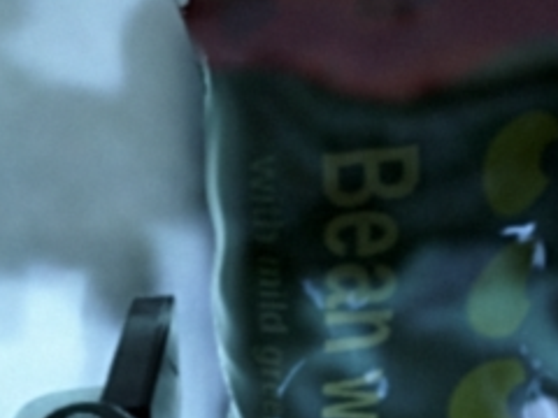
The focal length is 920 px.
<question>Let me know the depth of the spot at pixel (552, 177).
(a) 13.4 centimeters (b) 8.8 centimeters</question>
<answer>a</answer>
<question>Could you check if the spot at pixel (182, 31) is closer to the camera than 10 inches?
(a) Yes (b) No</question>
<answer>a</answer>
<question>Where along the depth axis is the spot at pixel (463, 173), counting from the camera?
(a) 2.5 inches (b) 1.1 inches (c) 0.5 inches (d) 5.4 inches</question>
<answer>d</answer>
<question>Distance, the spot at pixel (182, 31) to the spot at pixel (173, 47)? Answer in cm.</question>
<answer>0.3 centimeters.</answer>
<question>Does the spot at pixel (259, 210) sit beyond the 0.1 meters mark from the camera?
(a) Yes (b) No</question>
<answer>a</answer>
